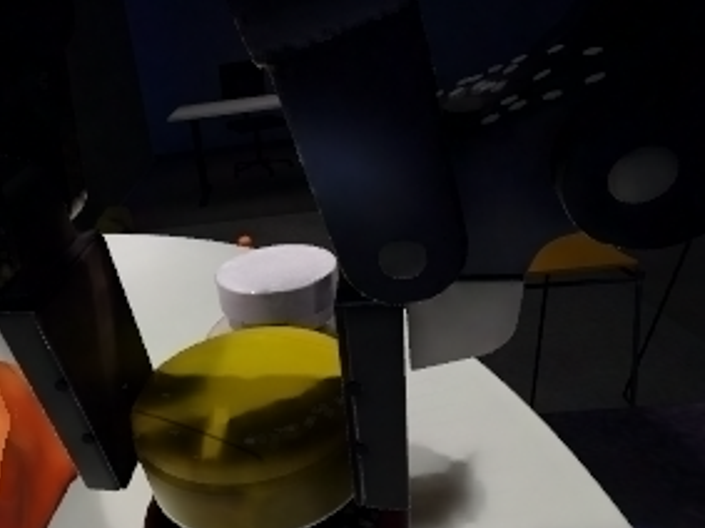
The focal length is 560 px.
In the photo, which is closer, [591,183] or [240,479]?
[591,183]

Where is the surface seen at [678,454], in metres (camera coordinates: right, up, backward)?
(0.211, -0.130, -0.414)

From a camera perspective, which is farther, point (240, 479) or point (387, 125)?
point (240, 479)

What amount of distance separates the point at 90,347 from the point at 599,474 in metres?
0.397

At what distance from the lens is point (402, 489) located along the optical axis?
0.076 m

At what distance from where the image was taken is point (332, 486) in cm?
8.1

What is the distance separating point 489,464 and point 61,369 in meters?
0.197

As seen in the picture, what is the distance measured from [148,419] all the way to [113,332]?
15 mm

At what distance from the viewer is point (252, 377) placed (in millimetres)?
89

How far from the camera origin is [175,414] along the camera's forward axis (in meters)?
0.082

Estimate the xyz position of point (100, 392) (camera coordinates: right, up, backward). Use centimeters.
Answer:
(-3.7, -1.9, -7.7)

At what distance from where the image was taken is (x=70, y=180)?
74 mm

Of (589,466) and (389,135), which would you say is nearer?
(389,135)

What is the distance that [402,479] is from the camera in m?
0.075

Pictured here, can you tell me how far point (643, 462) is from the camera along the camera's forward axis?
0.407m

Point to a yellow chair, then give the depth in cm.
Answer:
(591,250), 139.4 cm

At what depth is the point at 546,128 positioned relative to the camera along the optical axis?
5.3 cm

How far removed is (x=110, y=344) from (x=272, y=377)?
1.03 inches
